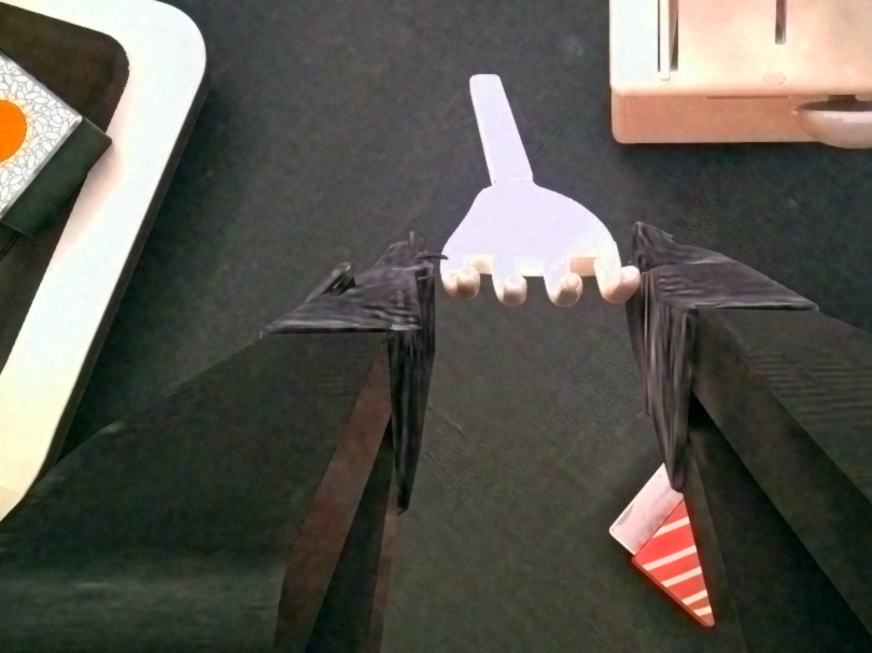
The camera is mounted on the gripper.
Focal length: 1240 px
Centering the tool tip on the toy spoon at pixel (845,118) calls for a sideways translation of 7.5 cm right.
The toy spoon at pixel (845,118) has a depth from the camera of 27.4 cm.
